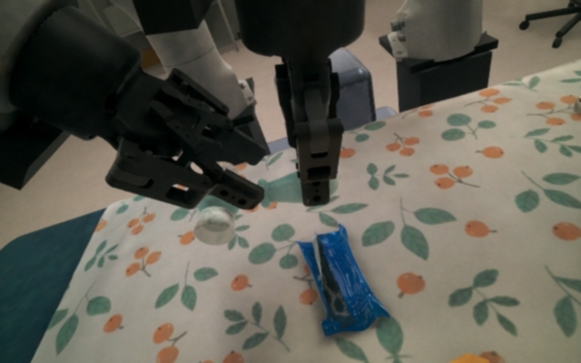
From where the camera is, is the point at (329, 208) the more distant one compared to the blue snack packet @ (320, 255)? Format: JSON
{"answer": true}
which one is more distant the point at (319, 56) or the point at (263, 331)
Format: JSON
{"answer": "point at (263, 331)"}
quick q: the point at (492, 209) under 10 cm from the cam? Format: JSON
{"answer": false}
